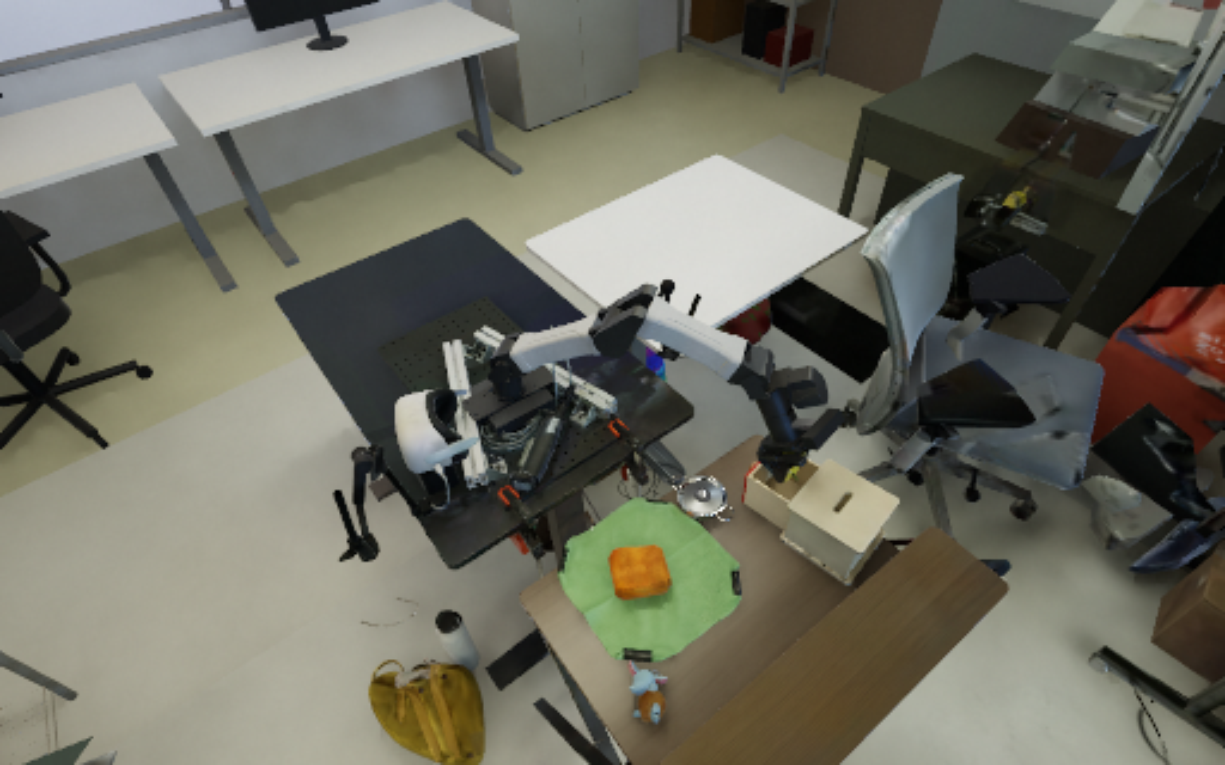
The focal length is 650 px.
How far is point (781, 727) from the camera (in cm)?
91.8
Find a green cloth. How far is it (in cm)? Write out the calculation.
Location: (623, 622)
Edges: (608, 516), (695, 639)
Size in pixels = √((695 − 608)² + (639 − 516)²) = 151 px
Actual size ≈ 29.4 cm
Distance = focal length × actual size ÷ size in pixels = 650 × 29.4 ÷ 151 = 126.6 cm
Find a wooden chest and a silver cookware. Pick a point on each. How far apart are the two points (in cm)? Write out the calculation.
Wooden chest: pixel (838, 539), depth ≈ 113.7 cm
Silver cookware: pixel (704, 491), depth ≈ 130.0 cm
Gap in the image plane ≈ 21.8 cm
Depth gap = 130.0 − 113.7 = 16.3 cm
Distance = √(gap in the image plane² + depth gap²) = √(21.8² + 16.3²) = 27.2 cm
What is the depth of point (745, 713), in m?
0.932
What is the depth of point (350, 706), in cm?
175.0
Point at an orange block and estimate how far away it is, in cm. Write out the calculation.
Location: (651, 570)
Edges: (610, 576), (667, 566)
Size in pixels = √((667 − 610)² + (576 − 566)²) = 58 px
Actual size ≈ 10.4 cm
Distance = focal length × actual size ÷ size in pixels = 650 × 10.4 ÷ 58 = 116.6 cm
